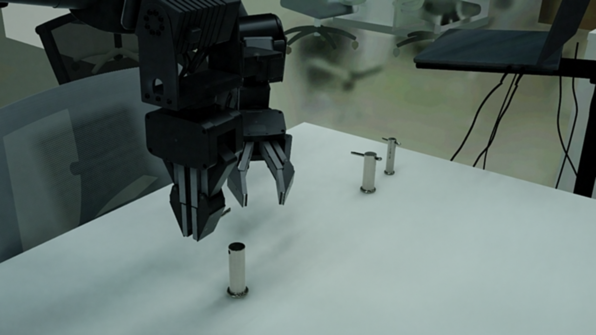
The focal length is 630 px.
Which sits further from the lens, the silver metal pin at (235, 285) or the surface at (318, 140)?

the surface at (318, 140)

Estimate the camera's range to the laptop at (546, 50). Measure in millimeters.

approximately 1066 mm

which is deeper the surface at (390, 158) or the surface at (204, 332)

the surface at (390, 158)

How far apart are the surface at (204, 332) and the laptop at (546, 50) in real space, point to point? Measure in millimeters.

approximately 749 mm

